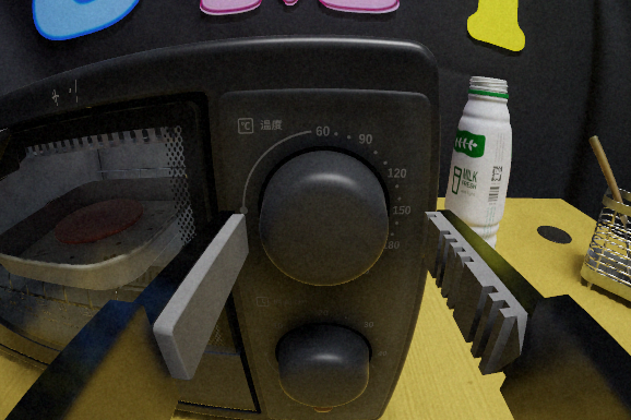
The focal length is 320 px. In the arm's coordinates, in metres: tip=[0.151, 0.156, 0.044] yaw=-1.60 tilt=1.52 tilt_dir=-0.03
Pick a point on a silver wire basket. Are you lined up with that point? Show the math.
Silver wire basket: pixel (599, 277)
Spot straight below the gripper: (335, 284)
Error right in the image ≈ 0.291 m
Error up in the image ≈ 0.131 m
Image right, in the arm's axes = (cos(yaw), sin(yaw)) = (cos(-1.60), sin(-1.60)) = (-0.029, -1.000)
Image up, in the arm's axes = (-sin(yaw), cos(yaw)) = (1.000, -0.029)
Move = error right × image right + error up × image up = 0.291 × (-0.029, -1.000) + 0.131 × (1.000, -0.029) = (0.123, -0.295) m
Goal = tip + move = (0.151, 0.156) + (0.123, -0.295) = (0.274, -0.139) m
Distance to move = √(0.123² + (-0.295)²) = 0.320 m
Lined up (within 0.02 m)? 0.320 ≥ 0.02, so no
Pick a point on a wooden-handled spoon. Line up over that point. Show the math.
Wooden-handled spoon: pixel (602, 159)
Spot straight below the gripper: (335, 284)
Error right in the image ≈ 0.312 m
Error up in the image ≈ 0.197 m
Image right, in the arm's axes = (cos(yaw), sin(yaw)) = (cos(-1.60), sin(-1.60)) = (-0.029, -1.000)
Image up, in the arm's axes = (-sin(yaw), cos(yaw)) = (1.000, -0.029)
Move = error right × image right + error up × image up = 0.312 × (-0.029, -1.000) + 0.197 × (1.000, -0.029) = (0.188, -0.318) m
Goal = tip + move = (0.151, 0.156) + (0.188, -0.318) = (0.339, -0.162) m
Distance to move = √(0.188² + (-0.318)²) = 0.369 m
Already lined up (within 0.02 m)? 0.369 ≥ 0.02, so no
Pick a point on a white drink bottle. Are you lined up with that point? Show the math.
White drink bottle: pixel (490, 118)
Spot straight below the gripper: (335, 284)
Error right in the image ≈ 0.142 m
Error up in the image ≈ 0.188 m
Image right, in the arm's axes = (cos(yaw), sin(yaw)) = (cos(-1.60), sin(-1.60)) = (-0.029, -1.000)
Image up, in the arm's axes = (-sin(yaw), cos(yaw)) = (1.000, -0.029)
Move = error right × image right + error up × image up = 0.142 × (-0.029, -1.000) + 0.188 × (1.000, -0.029) = (0.184, -0.147) m
Goal = tip + move = (0.151, 0.156) + (0.184, -0.147) = (0.335, 0.009) m
Distance to move = √(0.184² + (-0.147)²) = 0.236 m
Lined up (within 0.02 m)? 0.236 ≥ 0.02, so no
